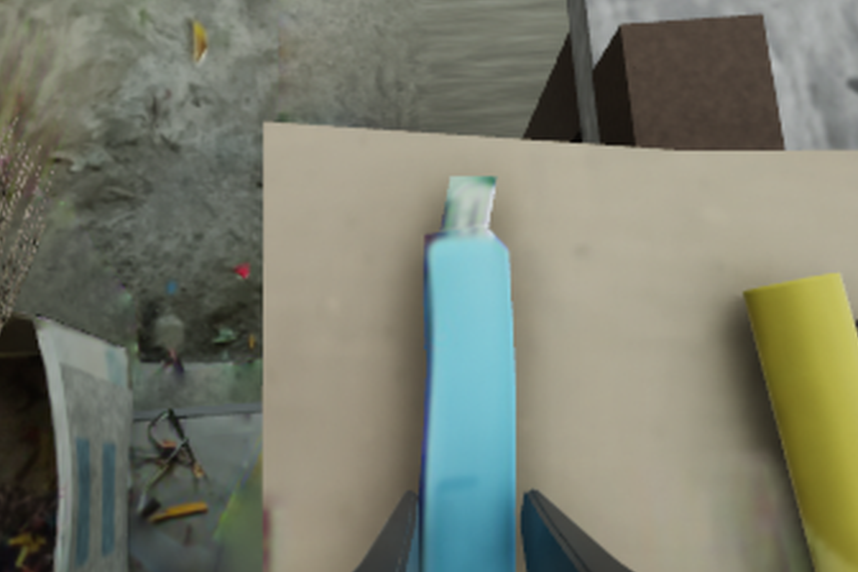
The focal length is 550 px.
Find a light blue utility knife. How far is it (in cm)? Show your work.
Location: (486, 565)
Endpoints: (424, 398), (515, 398)
Size in pixels = 515 - 424 = 91 px
True size: about 1.9 cm
Depth = focal length * true size / size in pixels = 550 * 1.9 / 91 = 11.5 cm
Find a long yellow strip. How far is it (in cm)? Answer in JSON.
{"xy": [797, 351], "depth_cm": 11.1}
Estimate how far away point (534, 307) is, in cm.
12.7
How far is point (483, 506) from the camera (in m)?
0.112
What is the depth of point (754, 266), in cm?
12.9
